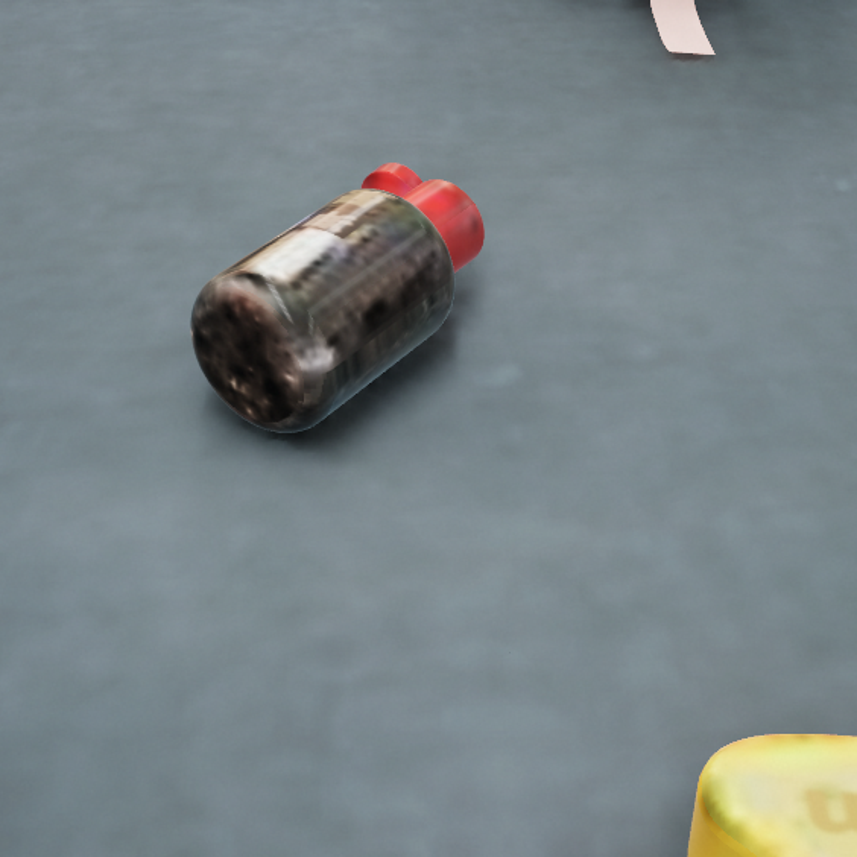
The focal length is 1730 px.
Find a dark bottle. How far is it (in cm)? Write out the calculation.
Pixel: (379, 245)
Opposite edges: (295, 223), (390, 366)
Span in the image = sqrt((390 - 295)^2 + (366 - 223)^2) = 172 px
True span ≈ 4.9 cm
Distance from the camera = focal length * true span / span in the image = 1730 * 4.9 / 172 = 49.3 cm
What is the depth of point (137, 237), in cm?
58.5
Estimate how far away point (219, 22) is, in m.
0.723
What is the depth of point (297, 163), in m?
0.628
